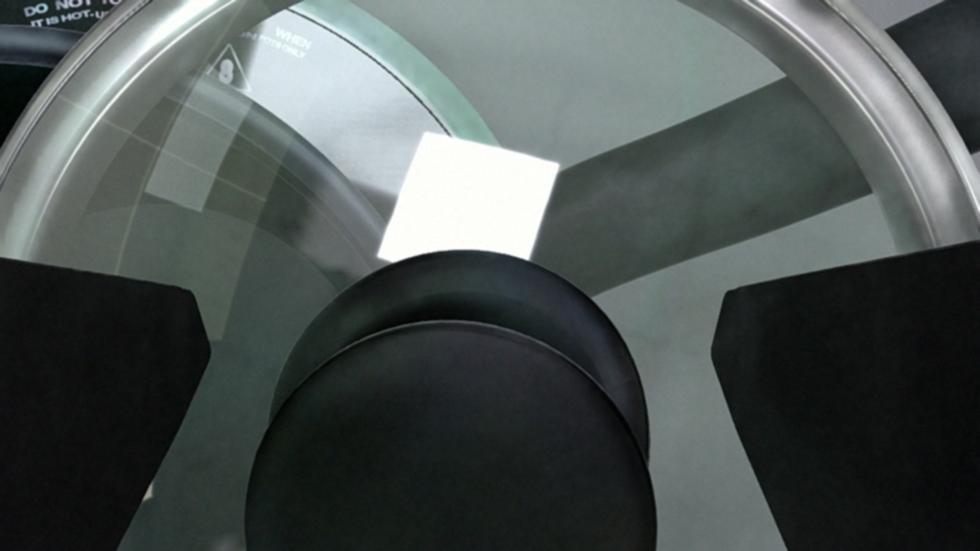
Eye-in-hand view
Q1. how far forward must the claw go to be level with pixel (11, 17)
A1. 0.145 m

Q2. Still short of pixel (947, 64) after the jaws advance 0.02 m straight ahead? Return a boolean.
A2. True

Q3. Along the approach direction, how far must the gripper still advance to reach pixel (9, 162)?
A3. 0.038 m

